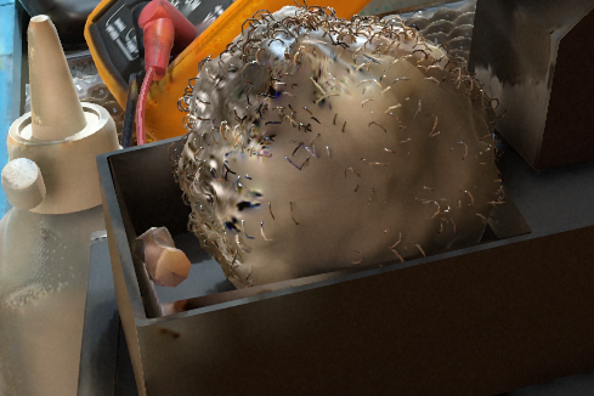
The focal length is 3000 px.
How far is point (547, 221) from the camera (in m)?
0.495
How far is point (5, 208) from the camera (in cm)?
78.8
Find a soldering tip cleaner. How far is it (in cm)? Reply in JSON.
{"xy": [277, 131], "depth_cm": 49.1}
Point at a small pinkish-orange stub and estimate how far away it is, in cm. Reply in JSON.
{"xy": [170, 265], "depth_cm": 48.1}
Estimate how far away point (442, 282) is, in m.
0.488
